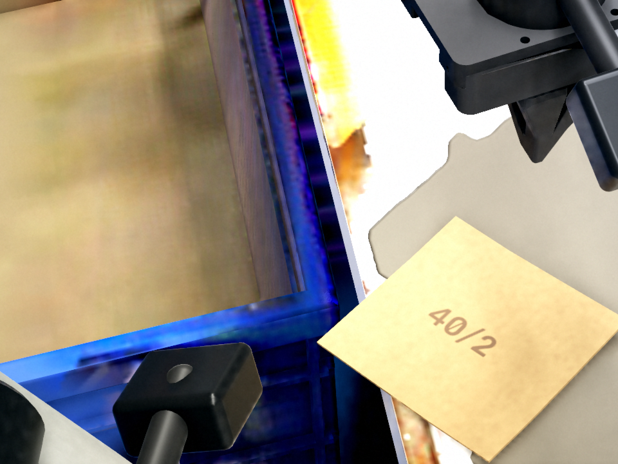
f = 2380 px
farther one between pixel (x=342, y=272) and pixel (x=474, y=459) - Pixel (x=342, y=272)
the brown paper slip seen at (x=458, y=338) depth - 1.08 meters
pixel (x=377, y=128) observed depth - 1.17 meters
camera proximity pixel (x=344, y=399) vs pixel (x=452, y=209) - Pixel (x=452, y=209)
camera depth of pixel (x=138, y=238) - 2.17 meters
